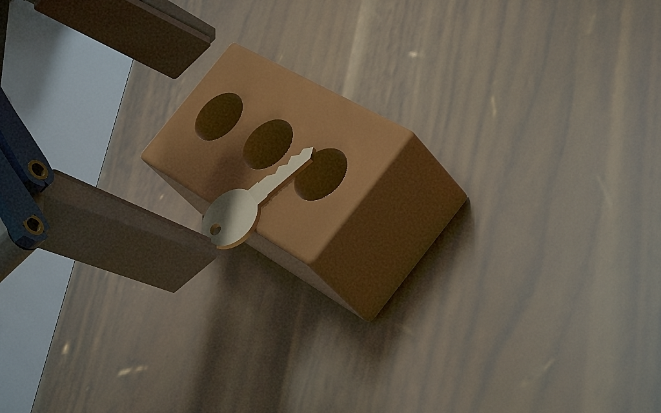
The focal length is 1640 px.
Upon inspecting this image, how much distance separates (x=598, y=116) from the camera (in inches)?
20.53

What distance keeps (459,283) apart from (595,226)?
0.153 ft

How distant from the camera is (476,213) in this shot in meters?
0.526

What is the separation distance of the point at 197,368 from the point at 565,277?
135 millimetres

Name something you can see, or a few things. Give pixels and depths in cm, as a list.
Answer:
- key [239,215]: 52.2 cm
- brown block [364,201]: 50.2 cm

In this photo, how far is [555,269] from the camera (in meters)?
0.498

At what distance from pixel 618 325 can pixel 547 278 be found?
1.24 inches

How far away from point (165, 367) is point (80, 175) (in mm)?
404

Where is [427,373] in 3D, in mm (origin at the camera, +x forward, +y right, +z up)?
(502, 30, -51)

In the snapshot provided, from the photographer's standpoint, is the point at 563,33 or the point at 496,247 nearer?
the point at 496,247

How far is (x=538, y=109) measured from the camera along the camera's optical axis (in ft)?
1.760

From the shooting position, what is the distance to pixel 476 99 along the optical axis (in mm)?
554

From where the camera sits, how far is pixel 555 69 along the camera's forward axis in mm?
542

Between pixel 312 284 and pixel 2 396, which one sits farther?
pixel 2 396

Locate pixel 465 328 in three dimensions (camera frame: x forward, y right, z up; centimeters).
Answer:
(50.4, 4.1, -3.7)

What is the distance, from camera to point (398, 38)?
590 millimetres

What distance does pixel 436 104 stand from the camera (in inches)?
22.14

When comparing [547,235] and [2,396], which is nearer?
[547,235]
